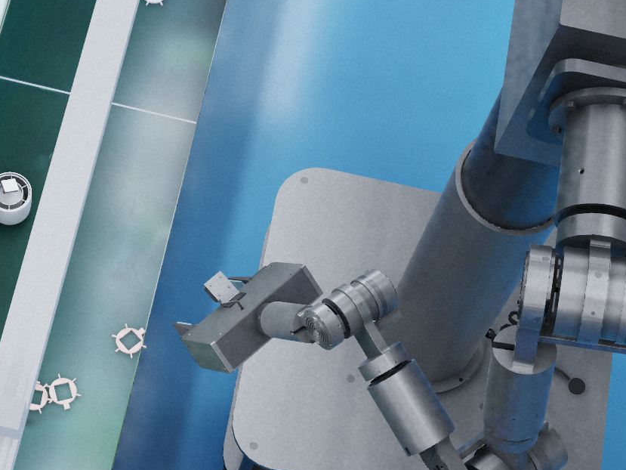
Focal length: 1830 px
Judge whether the white fan housing at (4, 193) lies more than 5 metres away from the camera. Answer yes or no.
no
Judge whether the surface at (430, 35) lies more than 6 metres away from the camera. Answer yes or no.
no
Judge whether the surface at (163, 453) lies more than 6 metres away from the camera. Answer yes or no.
no
Judge whether the surface at (291, 208) lies more than 4 metres away from the camera. Answer yes or no.
no
Judge whether the surface at (613, 303) lies more than 1.3 metres away from the camera. Answer yes or no.
yes
Judge whether the surface at (271, 367) lies more than 5 metres away from the camera. Answer yes or no.
no
The surface at (127, 224) or the surface at (16, 372), farther from camera? Answer in a sentence.
Looking at the surface at (127, 224) and the surface at (16, 372), the one further back is the surface at (127, 224).
Not the pixel distance, the real one: how far is the surface at (271, 367) from the white fan housing at (4, 193)? Answer in a sentence.
From the surface at (271, 367) to the white fan housing at (4, 193) it is 0.59 metres.
